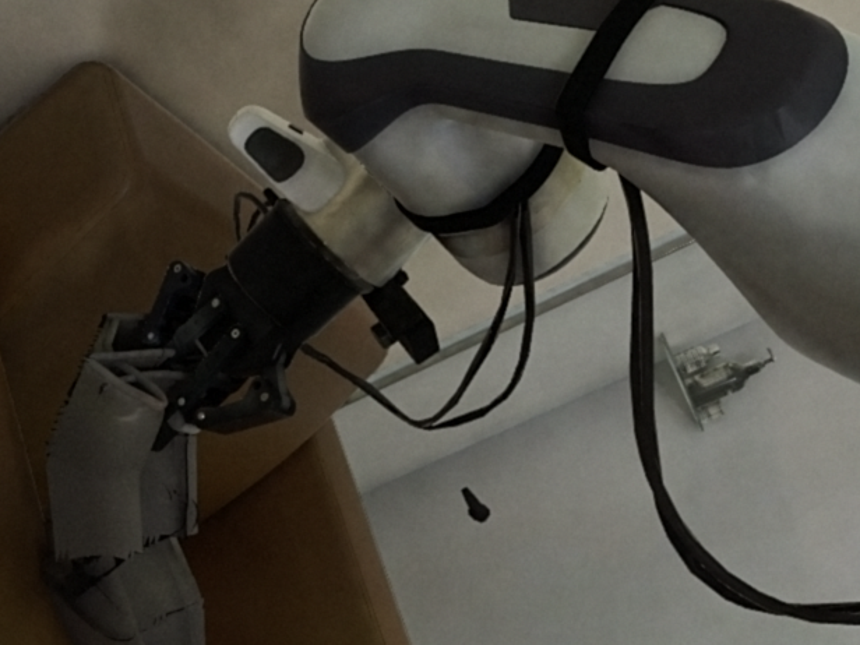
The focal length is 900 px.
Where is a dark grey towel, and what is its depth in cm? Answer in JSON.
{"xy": [127, 633], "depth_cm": 61.5}
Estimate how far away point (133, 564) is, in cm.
67.8
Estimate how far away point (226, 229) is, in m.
0.83
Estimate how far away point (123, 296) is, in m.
0.78
